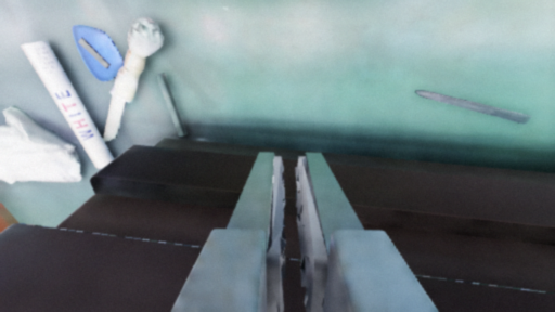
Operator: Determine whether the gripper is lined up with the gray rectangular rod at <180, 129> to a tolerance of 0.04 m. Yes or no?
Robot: no
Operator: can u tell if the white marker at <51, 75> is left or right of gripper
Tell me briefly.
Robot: For the white marker, it's left.
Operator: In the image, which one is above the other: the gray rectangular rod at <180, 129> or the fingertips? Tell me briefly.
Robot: The gray rectangular rod at <180, 129> appears above the fingertips in the image.
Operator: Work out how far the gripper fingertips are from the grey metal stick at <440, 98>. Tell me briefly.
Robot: About 0.156 m straight-line.
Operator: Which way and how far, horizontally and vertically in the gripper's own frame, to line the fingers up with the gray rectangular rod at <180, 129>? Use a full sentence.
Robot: The gripper should go 0.088 m to the left and 0.027 m down.
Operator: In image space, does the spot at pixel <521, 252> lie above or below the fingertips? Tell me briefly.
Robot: The spot at pixel <521, 252> appears below the fingertips in the frame.
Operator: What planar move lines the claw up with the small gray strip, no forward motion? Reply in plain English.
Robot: Needs 0.137 m to the left and 0.026 m up to point at the small gray strip.
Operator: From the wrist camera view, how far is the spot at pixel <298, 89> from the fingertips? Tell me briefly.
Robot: Around 0.127 m to the spot at pixel <298, 89>.
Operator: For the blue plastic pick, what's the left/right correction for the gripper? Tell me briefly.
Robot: 0.133 m to the left, roughly.
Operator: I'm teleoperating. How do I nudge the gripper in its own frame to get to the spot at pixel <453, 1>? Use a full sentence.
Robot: The move is 0.098 m to the right, 0.061 m up and 0.109 m forward.
